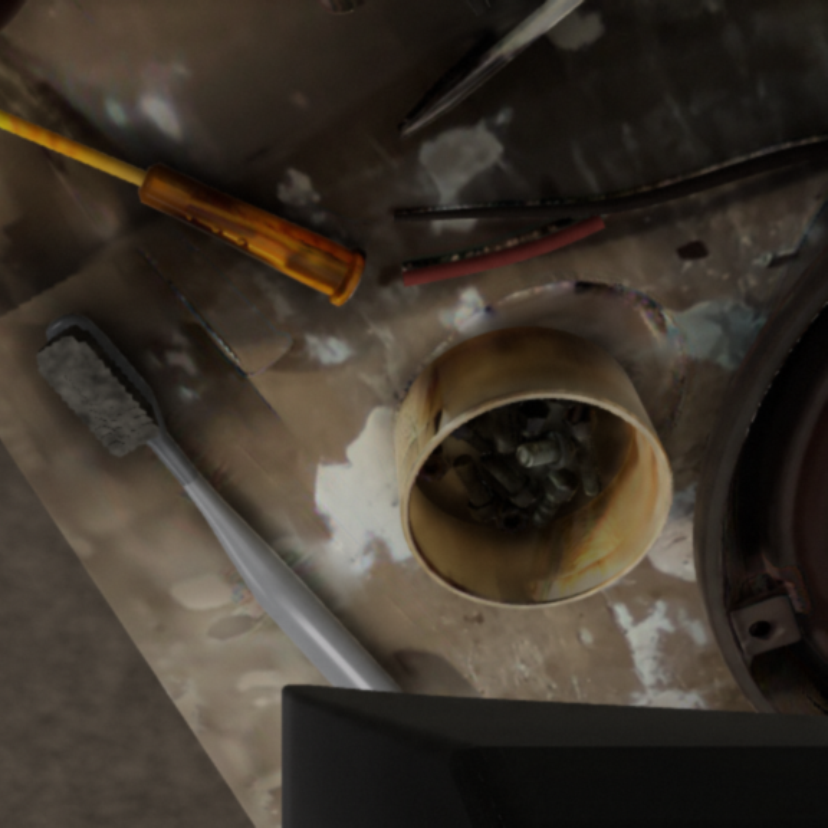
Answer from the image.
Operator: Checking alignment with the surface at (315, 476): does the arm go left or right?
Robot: right
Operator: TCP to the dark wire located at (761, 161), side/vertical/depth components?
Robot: right 11.8 cm / up 4.6 cm / forward 19.2 cm
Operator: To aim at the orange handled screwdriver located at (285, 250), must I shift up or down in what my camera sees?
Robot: up
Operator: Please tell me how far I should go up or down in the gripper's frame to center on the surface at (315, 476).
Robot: down 3.1 cm
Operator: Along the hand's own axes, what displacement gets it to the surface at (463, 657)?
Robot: right 6.6 cm / down 8.7 cm / forward 25.0 cm
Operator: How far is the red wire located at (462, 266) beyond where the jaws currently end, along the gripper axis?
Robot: 20.1 cm
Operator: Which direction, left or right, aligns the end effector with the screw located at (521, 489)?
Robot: right
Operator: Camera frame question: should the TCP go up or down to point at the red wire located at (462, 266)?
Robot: up
